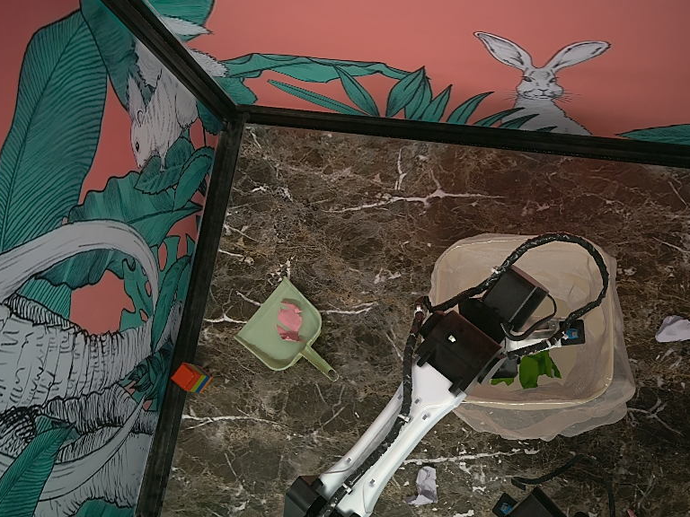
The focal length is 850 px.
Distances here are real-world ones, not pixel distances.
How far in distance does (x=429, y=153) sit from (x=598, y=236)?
0.291 m

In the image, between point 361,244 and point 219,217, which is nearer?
point 361,244

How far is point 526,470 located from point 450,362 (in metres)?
0.428

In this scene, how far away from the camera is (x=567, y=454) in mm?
1235

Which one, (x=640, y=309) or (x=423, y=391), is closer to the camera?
(x=423, y=391)

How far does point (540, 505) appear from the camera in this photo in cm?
95.6

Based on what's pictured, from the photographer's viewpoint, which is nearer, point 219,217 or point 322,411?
point 322,411

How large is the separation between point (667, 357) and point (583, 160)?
318 millimetres

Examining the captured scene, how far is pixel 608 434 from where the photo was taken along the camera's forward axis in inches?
48.39

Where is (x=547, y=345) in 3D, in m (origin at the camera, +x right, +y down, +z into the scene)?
(0.236, 0.101, 1.005)

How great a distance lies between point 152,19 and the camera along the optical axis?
1.168 meters

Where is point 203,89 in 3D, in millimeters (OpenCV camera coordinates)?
(-227, -272, 1355)

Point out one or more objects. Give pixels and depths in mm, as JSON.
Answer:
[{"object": "white paper scrap", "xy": [667, 334], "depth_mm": 1233}, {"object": "white crumpled scrap", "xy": [428, 489], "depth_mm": 1260}, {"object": "pink paper scrap", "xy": [292, 317], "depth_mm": 1362}, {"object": "pale green dustpan", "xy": [265, 340], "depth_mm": 1366}, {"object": "green paper scrap", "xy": [531, 365], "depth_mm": 1226}]

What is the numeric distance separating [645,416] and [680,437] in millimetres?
52

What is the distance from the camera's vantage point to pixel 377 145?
54.87 inches

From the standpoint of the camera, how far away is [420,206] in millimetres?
1358

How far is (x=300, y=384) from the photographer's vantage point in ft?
4.395

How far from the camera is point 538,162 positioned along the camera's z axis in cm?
133.2
